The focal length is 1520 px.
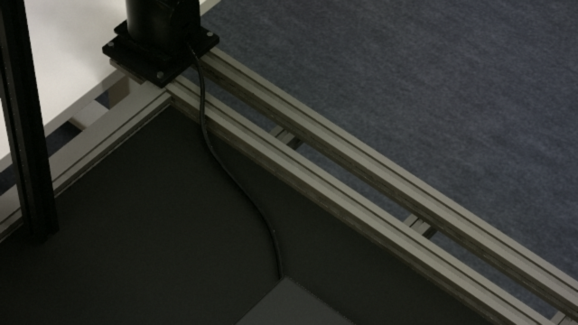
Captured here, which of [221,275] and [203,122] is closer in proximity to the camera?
[221,275]

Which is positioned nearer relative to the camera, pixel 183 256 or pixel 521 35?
pixel 183 256

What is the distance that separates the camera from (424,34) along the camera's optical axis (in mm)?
3178

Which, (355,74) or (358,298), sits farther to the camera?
(355,74)

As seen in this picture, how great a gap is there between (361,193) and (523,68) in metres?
0.48

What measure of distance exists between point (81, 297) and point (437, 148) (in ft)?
4.32

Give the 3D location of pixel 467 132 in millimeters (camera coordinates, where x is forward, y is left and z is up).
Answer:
(3008, -354, 60)

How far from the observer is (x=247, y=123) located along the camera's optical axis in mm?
1938

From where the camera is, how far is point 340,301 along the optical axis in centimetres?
179.5

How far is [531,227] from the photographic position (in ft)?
9.39

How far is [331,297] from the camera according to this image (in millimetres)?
1798

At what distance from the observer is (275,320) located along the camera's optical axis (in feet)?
5.55

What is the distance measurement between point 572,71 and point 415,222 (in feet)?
4.36

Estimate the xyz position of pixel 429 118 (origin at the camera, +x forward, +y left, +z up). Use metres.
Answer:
(3.029, -0.280, 0.087)

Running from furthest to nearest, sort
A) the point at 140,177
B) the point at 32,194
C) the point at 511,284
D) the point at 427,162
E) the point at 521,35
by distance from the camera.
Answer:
the point at 521,35, the point at 427,162, the point at 511,284, the point at 140,177, the point at 32,194

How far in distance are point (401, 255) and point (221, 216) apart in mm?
227

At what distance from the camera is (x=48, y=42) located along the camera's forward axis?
210.1 centimetres

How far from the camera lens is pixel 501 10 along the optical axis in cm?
322.9

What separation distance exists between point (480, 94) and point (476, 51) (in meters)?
0.12

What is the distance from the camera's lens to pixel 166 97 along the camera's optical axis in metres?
1.97

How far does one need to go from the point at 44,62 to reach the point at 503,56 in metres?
1.32

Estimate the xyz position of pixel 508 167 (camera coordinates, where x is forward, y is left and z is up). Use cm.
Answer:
(295.3, -42.6, -1.0)

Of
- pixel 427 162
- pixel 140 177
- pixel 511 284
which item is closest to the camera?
pixel 140 177
